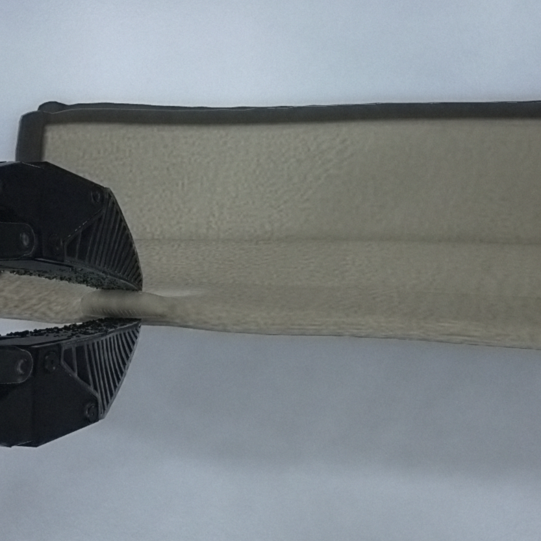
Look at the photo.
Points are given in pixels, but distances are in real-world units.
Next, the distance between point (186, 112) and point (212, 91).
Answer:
2.1 centimetres
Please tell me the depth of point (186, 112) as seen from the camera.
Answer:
30.9 centimetres
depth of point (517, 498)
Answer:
23.5 centimetres
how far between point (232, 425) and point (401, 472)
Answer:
8.7 centimetres
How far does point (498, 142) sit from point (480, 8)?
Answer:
8.5 centimetres
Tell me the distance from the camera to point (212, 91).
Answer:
31.4 centimetres
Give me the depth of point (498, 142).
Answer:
27.3 centimetres
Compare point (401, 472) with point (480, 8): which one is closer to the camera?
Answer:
Point (401, 472)
